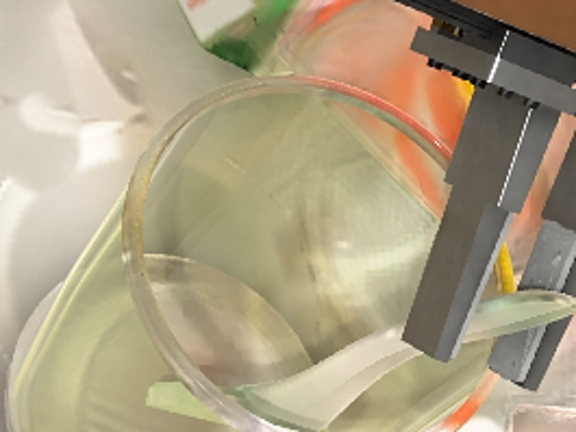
depth of the spot at x=377, y=70 relative to the spot at x=514, y=320, how much more
Tell me briefly. Roughly 6.6 inches.
Order the spot at x=555, y=3 and the spot at x=266, y=14 by distance to the camera: which is closest? Tell me briefly. the spot at x=555, y=3
What depth would a depth sensor at the camera report for the spot at x=481, y=157? Tell me briefly. Roughly 27.1 inches.
